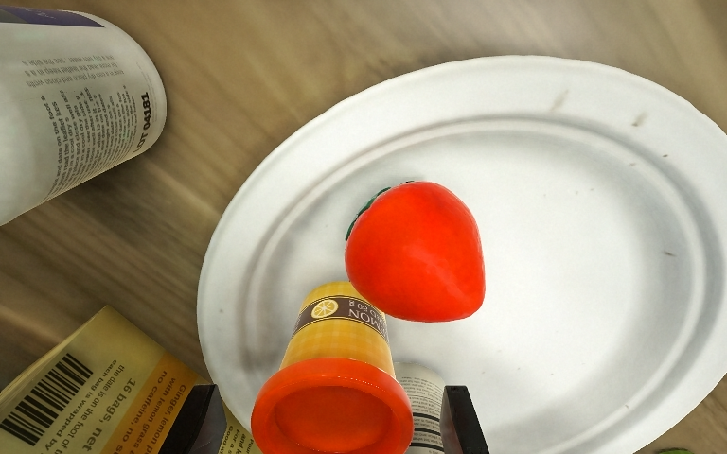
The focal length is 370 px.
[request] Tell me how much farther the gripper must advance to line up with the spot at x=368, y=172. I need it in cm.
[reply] 4 centimeters.
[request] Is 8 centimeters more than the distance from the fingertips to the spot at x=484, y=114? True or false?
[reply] False.
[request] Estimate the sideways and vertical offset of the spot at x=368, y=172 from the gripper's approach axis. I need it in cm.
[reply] Right 1 centimeter; up 6 centimeters.
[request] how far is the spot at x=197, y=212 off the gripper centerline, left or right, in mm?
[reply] Left 54 millimeters.
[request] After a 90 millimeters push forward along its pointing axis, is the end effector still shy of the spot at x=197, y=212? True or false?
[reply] False.
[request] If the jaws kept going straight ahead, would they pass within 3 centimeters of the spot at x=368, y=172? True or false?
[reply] False.
